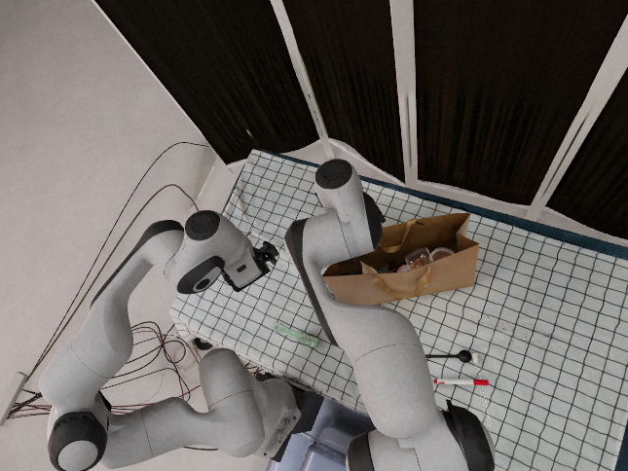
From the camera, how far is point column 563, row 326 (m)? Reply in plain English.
The camera is 1.32 metres from point column 563, row 326.
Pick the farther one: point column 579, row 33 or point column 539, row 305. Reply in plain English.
Looks like point column 539, row 305.
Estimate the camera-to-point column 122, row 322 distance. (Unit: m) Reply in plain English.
About 0.93 metres from the camera.
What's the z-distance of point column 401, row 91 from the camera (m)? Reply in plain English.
Roughly 1.41 metres from the viewpoint.
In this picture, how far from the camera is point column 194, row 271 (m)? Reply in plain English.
Point column 194, row 271 sits about 0.92 metres away.
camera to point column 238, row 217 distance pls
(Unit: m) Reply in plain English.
The camera is 1.66 metres from point column 238, row 217.
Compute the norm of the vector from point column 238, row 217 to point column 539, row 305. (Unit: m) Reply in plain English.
It's about 1.01 metres.
